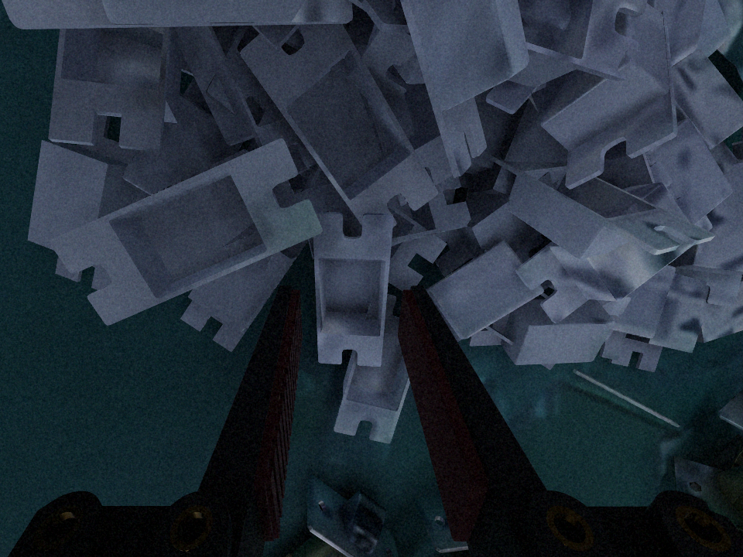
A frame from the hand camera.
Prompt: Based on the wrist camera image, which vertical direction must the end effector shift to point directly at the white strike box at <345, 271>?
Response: up

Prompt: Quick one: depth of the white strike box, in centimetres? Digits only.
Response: 12.9

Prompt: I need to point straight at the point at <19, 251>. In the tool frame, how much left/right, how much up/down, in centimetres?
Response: left 12.2, up 2.1

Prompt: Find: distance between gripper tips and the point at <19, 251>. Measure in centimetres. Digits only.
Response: 12.4

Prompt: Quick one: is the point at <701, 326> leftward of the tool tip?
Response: No

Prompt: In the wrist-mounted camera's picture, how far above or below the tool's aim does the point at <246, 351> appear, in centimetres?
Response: down 2.5

